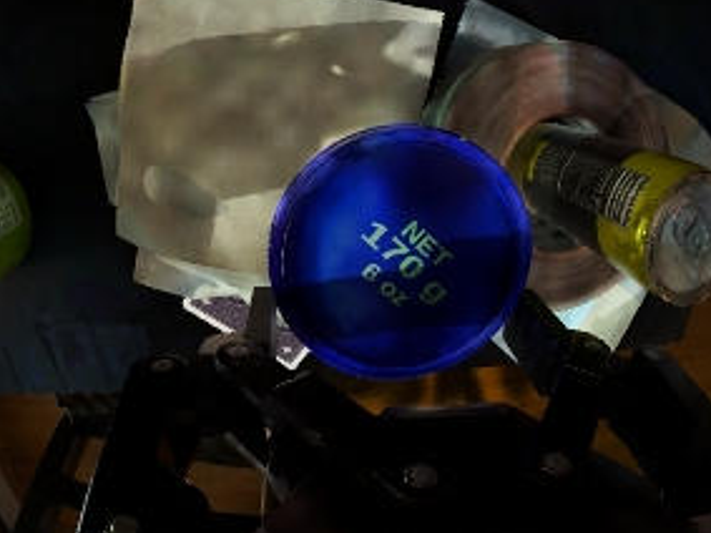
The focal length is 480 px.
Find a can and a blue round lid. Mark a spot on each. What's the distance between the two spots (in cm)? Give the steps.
Can: pixel (699, 227), depth ≈ 14.5 cm
Blue round lid: pixel (358, 225), depth ≈ 14.3 cm
Offset in the image plane ≈ 13.0 cm
Depth offset = 14.5 − 14.3 = 0.2 cm
Straight-line distance = √(offset in the image plane² + depth offset²) = √(13.0² + 0.2²) = 13.0 cm
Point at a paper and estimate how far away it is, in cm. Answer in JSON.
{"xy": [345, 69], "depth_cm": 23.6}
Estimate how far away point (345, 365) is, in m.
0.166
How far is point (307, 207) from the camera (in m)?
0.140
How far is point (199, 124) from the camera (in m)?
0.243
